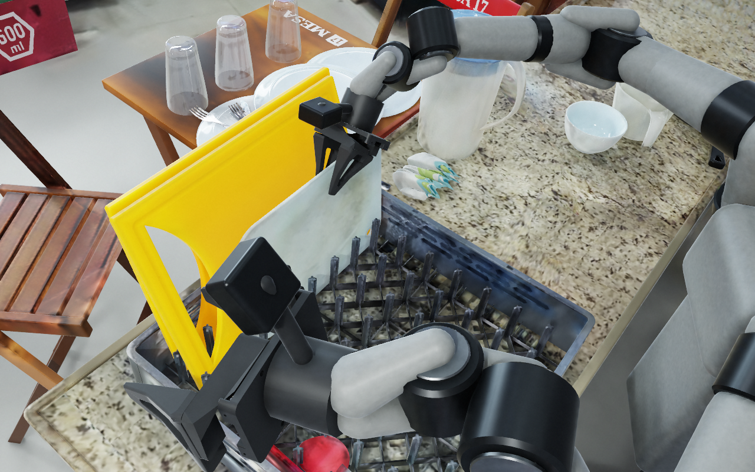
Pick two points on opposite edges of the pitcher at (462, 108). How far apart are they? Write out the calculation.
Actual size ≈ 18.5 cm
Edges: (420, 106), (515, 112)
Size in pixels = √((515 − 420)² + (112 − 106)²) = 95 px
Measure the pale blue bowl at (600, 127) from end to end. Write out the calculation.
Actual size ≈ 12.6 cm
Edges: (565, 127), (627, 127)
Size in pixels = 627 − 565 = 62 px
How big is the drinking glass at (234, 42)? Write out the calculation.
Actual size ≈ 15.6 cm
Edges: (234, 15), (234, 92)
Size in pixels = 92 − 15 = 77 px
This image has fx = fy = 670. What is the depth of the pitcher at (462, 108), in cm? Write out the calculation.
Depth = focal length × actual size / size in pixels = 670 × 18.5 / 95 = 130.5 cm
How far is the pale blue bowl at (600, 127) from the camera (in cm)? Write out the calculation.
Depth = focal length × actual size / size in pixels = 670 × 12.6 / 62 = 136.2 cm
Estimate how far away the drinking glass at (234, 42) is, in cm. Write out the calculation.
Depth = focal length × actual size / size in pixels = 670 × 15.6 / 77 = 135.7 cm
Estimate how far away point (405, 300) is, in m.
1.09
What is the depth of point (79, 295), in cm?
134.7
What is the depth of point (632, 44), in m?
0.92
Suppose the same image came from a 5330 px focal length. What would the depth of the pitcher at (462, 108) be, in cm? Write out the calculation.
Depth = focal length × actual size / size in pixels = 5330 × 18.5 / 95 = 1037.9 cm
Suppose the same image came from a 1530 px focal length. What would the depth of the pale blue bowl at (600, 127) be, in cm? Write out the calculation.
Depth = focal length × actual size / size in pixels = 1530 × 12.6 / 62 = 310.9 cm
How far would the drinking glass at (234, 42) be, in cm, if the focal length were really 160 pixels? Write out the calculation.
Depth = focal length × actual size / size in pixels = 160 × 15.6 / 77 = 32.4 cm
